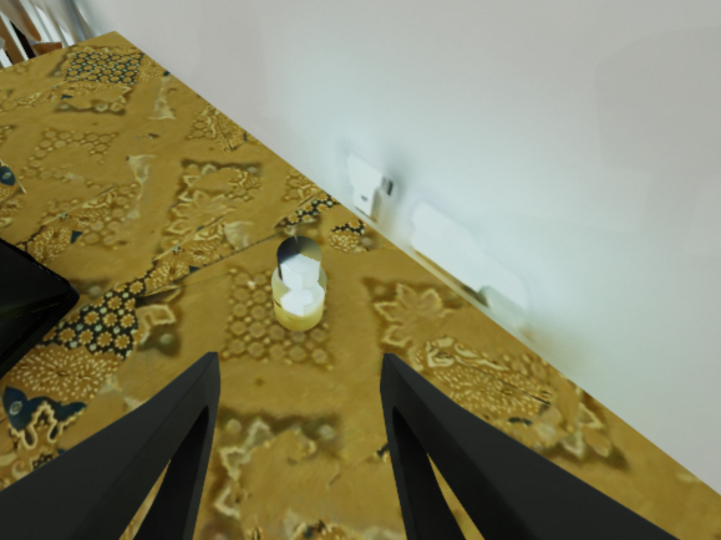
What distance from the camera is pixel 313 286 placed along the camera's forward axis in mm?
208

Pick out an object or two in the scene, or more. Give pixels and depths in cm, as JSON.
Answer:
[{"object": "small bottle", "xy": [294, 312], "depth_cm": 21.7}]

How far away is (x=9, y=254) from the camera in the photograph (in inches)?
8.15

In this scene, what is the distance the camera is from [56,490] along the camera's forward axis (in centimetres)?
4.6

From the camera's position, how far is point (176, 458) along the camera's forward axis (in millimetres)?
89

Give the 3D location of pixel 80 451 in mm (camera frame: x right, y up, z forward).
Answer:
(-47, -29, 55)

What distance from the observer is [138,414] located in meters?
0.067

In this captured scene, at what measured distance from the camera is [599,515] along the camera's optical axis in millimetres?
56

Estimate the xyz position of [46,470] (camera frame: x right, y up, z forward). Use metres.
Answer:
(-0.048, -0.029, 0.049)

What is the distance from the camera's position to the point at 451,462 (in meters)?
0.072

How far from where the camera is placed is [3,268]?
19.4 cm
